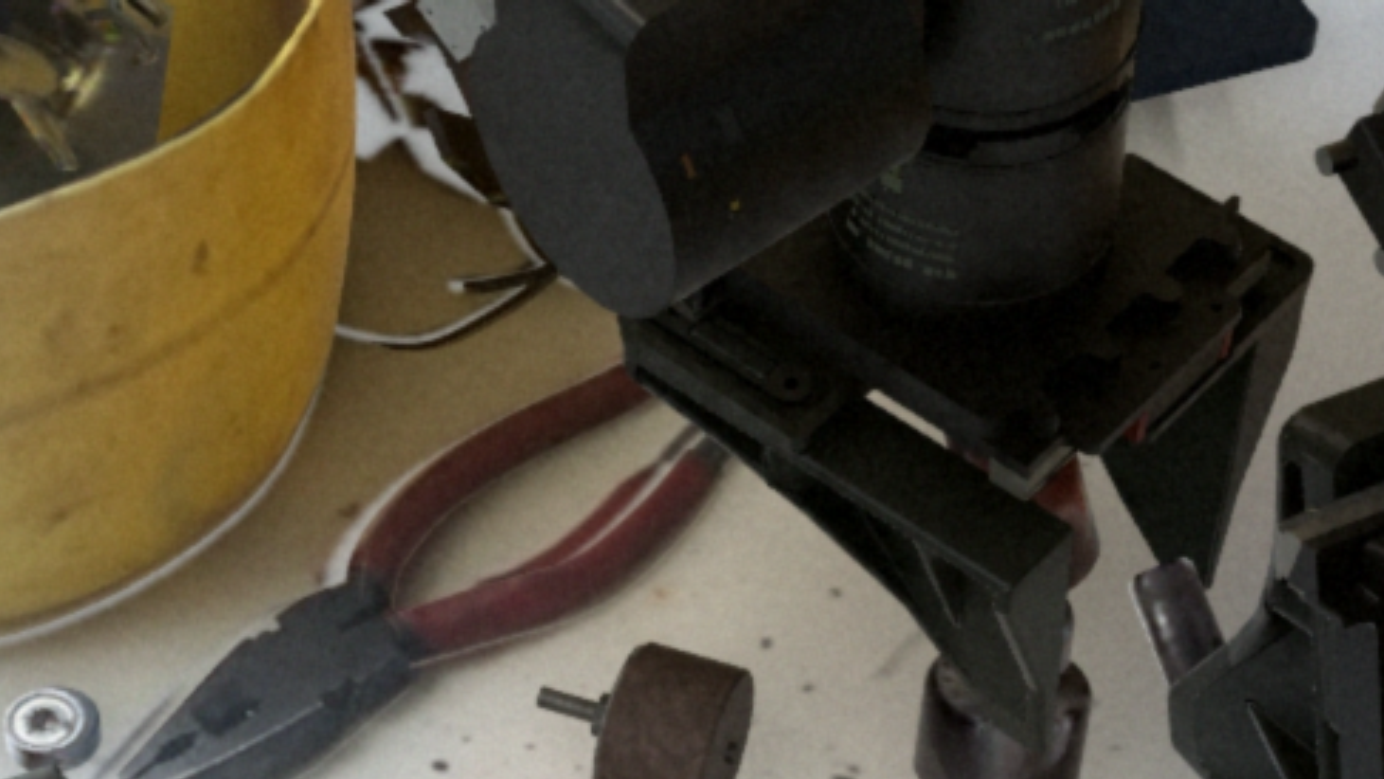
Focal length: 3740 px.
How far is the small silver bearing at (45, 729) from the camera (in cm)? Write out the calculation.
True span ≈ 2.2 cm
Edge pixels: (3, 729), (101, 729)
Span in pixels = 101 − 3 = 98 px
Distance = focal length × true span / span in pixels = 3740 × 2.2 / 98 = 84.0 cm
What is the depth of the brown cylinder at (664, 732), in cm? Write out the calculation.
True span ≈ 4.7 cm
Edge pixels: (537, 695), (741, 755)
Span in pixels = √((741 − 537)² + (755 − 695)²) = 213 px
Distance = focal length × true span / span in pixels = 3740 × 4.7 / 213 = 82.5 cm
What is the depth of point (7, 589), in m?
0.836
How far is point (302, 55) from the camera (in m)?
0.806
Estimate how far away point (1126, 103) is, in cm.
69.9
